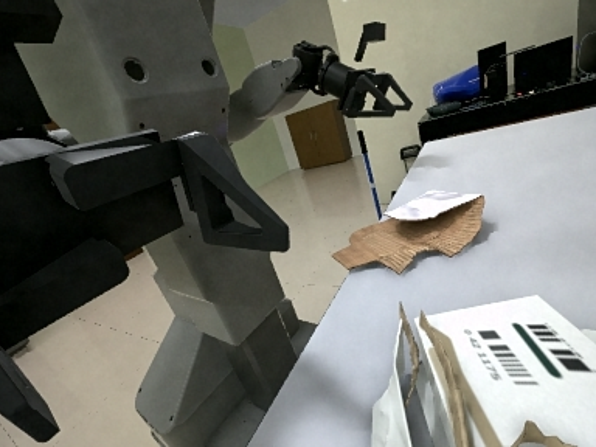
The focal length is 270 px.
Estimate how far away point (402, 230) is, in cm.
29.9
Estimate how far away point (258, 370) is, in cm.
62.3
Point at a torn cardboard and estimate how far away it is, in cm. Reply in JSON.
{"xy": [416, 233], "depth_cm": 28.3}
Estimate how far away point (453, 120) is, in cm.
129.3
